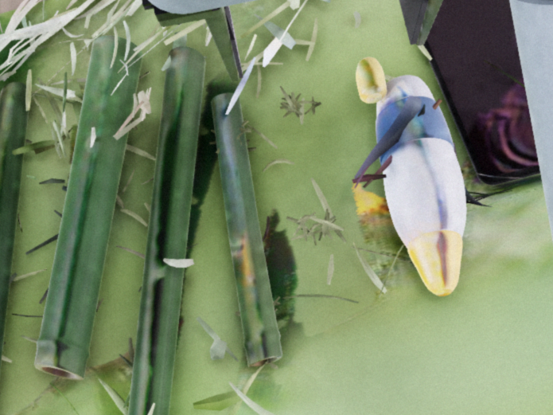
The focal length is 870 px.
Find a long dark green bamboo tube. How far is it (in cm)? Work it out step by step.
Location: (161, 359)
Edges: (141, 285), (182, 289)
Size in pixels = √((182 - 141)² + (289 - 285)²) = 41 px
True size ≈ 2.6 cm
Distance from the camera = focal length · true size / size in pixels = 870 · 2.6 / 41 = 55.2 cm
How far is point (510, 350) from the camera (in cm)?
51.6
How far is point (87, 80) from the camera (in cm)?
62.7
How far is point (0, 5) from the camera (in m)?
0.72
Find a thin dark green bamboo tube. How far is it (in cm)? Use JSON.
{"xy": [1, 167], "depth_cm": 60.9}
